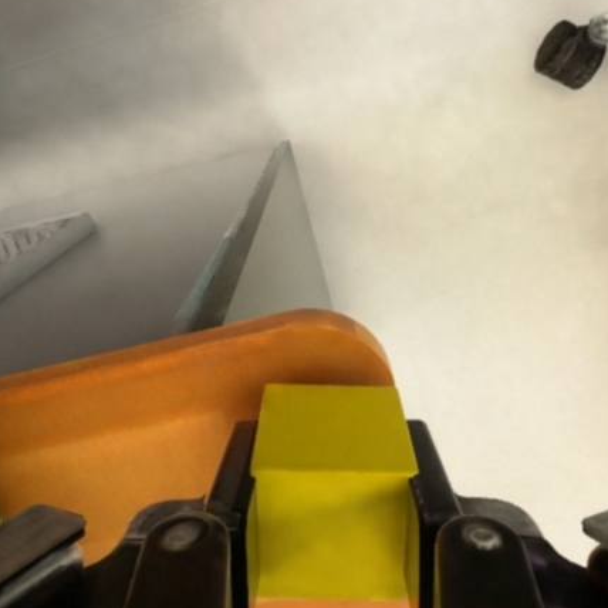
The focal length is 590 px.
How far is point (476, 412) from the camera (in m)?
0.807
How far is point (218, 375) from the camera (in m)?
0.137
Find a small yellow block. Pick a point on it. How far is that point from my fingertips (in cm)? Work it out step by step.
Where the fingertips would meet: at (331, 456), depth ≈ 12.6 cm
Small yellow block: at (324, 505), depth ≈ 10.2 cm
Ahead = object depth - fingertip depth = 10.2 - 12.6 = -2.4 cm
Right of the fingertips ≈ -0.1 cm
Down from the fingertips ≈ 0.1 cm
Total distance = √(ahead² + right² + down²) = √((-2.4)² + (-0.1)² + 0.1²) = 2.4 cm
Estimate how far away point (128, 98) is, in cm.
66.3
